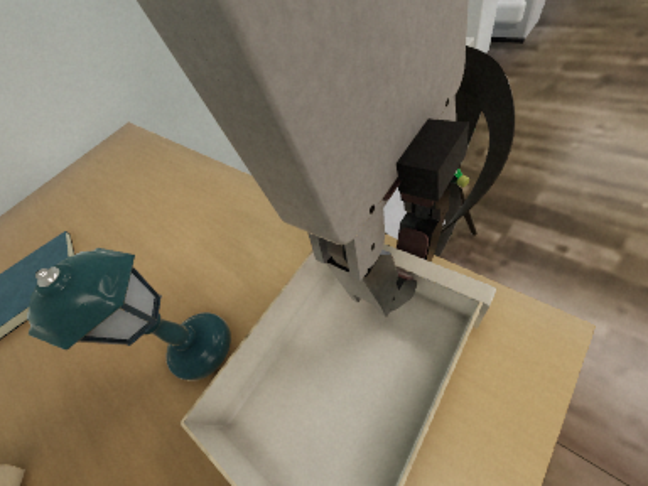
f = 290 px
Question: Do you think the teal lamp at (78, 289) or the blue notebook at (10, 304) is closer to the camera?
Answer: teal lamp

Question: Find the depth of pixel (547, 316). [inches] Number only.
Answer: 11.0

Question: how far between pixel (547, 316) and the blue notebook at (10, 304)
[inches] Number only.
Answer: 28.7

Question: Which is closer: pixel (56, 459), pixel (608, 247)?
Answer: pixel (56, 459)

